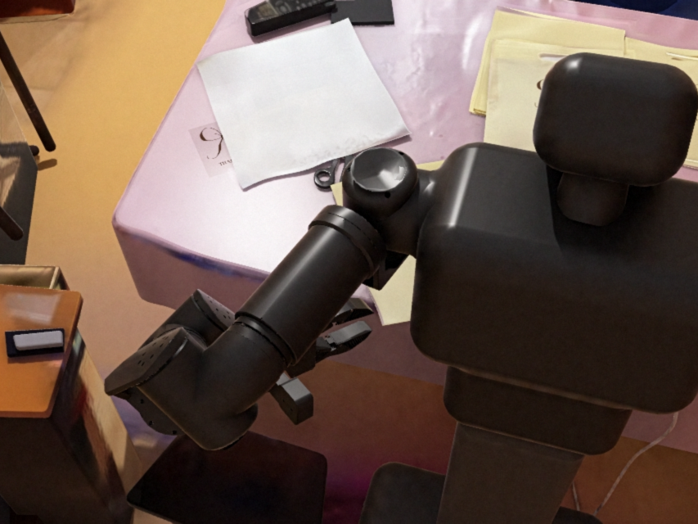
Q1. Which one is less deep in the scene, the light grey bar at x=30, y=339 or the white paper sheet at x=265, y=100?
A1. The light grey bar

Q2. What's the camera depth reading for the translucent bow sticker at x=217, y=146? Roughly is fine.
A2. Roughly 1.6 m

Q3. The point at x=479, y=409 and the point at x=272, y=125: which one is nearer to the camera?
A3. The point at x=479, y=409

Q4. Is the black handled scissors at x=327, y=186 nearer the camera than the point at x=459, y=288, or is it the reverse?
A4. The point at x=459, y=288

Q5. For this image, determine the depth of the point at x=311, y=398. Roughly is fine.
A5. Roughly 1.2 m

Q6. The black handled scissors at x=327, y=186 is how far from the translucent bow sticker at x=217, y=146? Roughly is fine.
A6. Roughly 0.2 m

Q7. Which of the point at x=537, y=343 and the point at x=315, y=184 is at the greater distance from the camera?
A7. The point at x=315, y=184

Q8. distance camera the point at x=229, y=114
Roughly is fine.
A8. Roughly 1.7 m

